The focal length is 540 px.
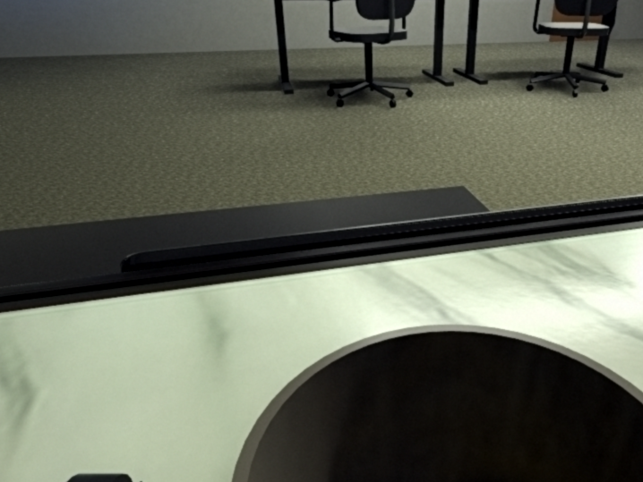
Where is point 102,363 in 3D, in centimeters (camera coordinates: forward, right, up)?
(16.6, -6.2, -3.5)

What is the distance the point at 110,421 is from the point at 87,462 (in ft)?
0.041

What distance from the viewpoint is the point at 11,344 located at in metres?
0.178

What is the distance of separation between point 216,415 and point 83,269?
22.25 inches

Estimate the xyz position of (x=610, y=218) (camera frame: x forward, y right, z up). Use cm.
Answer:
(23.0, 13.3, 1.0)

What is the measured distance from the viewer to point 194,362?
16.2cm

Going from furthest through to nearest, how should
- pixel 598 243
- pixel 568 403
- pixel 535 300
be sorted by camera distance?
pixel 598 243 > pixel 535 300 > pixel 568 403

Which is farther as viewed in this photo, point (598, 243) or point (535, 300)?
point (598, 243)

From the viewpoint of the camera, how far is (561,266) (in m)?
0.196

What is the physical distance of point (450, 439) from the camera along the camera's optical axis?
10.1cm

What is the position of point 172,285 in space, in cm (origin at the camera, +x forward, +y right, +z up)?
(20.3, -5.2, -1.6)

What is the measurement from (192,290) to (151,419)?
0.204 feet

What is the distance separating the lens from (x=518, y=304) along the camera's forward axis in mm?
175

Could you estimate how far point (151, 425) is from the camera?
14.2cm

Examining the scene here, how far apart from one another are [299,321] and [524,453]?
3.67 inches

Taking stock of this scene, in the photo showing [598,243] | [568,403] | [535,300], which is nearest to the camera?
[568,403]

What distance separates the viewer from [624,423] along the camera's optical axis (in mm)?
77

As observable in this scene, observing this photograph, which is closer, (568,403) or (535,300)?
(568,403)

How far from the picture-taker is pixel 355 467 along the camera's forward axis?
0.321 feet

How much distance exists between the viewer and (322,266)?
208 mm

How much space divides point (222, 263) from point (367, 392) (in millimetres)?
130
